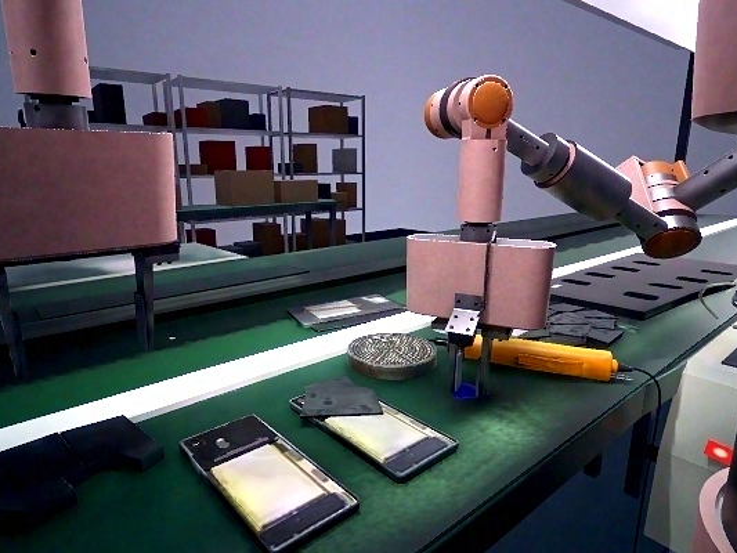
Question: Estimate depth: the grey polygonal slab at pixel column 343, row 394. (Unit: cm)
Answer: ~49.0 cm.

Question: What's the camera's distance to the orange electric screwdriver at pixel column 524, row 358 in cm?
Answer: ~57.4 cm.

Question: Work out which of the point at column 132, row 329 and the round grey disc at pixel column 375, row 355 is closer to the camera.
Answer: The round grey disc at pixel column 375, row 355.

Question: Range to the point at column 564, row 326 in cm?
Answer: ~69.5 cm.

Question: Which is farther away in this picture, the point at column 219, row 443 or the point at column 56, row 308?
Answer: The point at column 56, row 308.

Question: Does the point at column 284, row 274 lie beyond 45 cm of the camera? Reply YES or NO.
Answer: YES.

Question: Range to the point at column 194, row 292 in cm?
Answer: ~91.6 cm.

